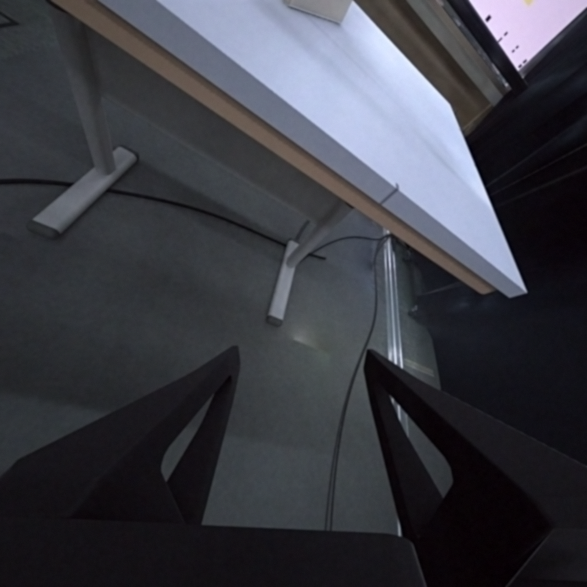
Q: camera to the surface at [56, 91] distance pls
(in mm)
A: Its depth is about 772 mm.
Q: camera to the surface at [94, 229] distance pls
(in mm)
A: Its depth is about 667 mm.
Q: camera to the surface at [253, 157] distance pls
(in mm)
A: Its depth is about 608 mm.
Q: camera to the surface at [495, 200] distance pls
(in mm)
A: Its depth is about 1147 mm.
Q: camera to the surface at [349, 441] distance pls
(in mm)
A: Its depth is about 807 mm.
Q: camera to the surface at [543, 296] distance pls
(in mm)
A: Its depth is about 836 mm.
